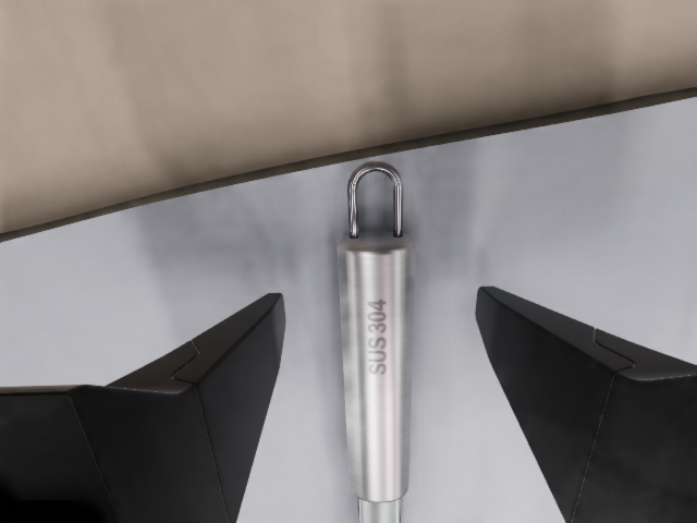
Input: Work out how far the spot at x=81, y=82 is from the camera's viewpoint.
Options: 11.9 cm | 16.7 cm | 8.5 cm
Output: 11.9 cm
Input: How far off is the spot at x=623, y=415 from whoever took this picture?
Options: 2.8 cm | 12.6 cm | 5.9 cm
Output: 5.9 cm
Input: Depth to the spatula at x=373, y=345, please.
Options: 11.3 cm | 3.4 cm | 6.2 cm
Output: 11.3 cm
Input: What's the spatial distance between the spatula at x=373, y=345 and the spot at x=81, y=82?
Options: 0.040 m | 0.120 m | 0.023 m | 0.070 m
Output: 0.120 m
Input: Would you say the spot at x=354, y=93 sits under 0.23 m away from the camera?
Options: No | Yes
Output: Yes
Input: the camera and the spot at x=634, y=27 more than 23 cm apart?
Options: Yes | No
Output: No
